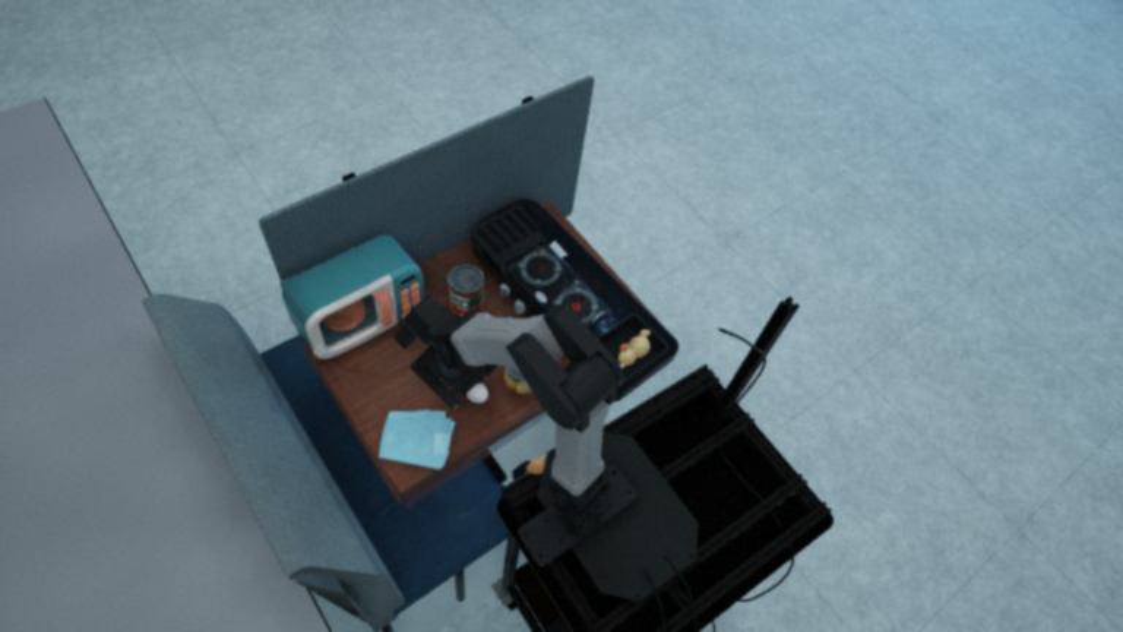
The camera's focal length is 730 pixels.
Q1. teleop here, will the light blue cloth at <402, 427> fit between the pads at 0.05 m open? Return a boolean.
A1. false

